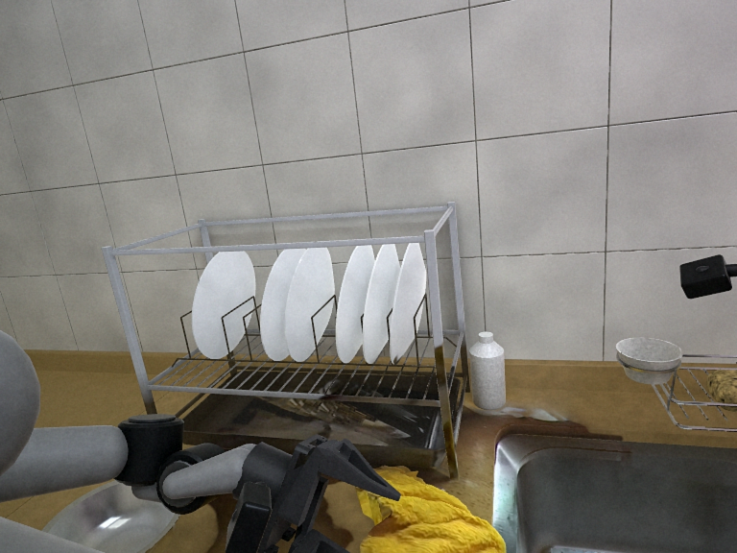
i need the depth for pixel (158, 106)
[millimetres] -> Around 917 millimetres.
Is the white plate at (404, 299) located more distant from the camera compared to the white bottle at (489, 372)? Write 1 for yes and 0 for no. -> 0
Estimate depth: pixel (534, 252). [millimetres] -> Around 802 millimetres.
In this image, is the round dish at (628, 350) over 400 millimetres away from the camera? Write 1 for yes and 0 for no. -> 1
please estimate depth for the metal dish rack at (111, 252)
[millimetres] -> About 706 millimetres from the camera.
